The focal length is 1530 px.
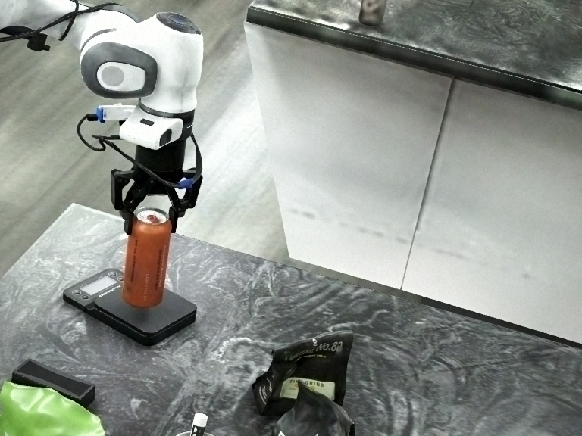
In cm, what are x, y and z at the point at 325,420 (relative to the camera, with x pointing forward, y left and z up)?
(204.0, -4.6, -27.1)

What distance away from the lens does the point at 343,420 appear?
78.48 inches

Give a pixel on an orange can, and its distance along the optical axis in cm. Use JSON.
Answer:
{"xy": [145, 243], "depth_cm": 237.0}

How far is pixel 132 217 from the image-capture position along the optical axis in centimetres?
236.4

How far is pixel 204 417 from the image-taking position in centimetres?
207.7

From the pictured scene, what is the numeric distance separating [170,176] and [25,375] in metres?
0.375

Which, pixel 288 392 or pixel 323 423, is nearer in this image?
pixel 323 423

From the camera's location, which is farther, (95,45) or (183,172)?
(183,172)

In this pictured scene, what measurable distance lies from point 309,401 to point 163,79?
1.742 ft

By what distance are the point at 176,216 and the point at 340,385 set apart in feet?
1.211

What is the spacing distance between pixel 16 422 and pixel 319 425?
40.1cm

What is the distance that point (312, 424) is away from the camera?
6.746 feet

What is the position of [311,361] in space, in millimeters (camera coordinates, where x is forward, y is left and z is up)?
(2299, -30, -216)

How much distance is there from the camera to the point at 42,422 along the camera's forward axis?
193.6cm

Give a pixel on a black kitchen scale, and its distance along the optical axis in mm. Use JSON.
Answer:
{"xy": [95, 297], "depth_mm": 2506}

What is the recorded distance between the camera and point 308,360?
2.298 metres

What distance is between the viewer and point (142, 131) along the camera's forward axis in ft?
7.355

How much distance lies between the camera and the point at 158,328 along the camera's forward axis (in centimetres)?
243.0

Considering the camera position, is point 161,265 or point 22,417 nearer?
point 22,417
